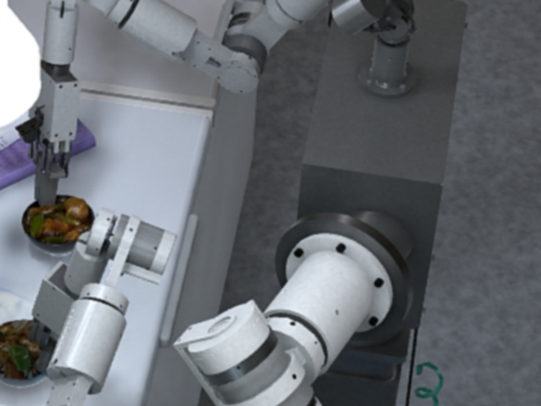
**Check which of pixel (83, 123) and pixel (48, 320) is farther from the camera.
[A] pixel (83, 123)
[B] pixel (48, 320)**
A

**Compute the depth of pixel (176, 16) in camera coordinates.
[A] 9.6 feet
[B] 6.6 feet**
A

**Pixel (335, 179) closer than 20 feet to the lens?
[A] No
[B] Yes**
B

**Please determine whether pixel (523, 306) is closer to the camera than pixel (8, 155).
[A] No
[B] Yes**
A

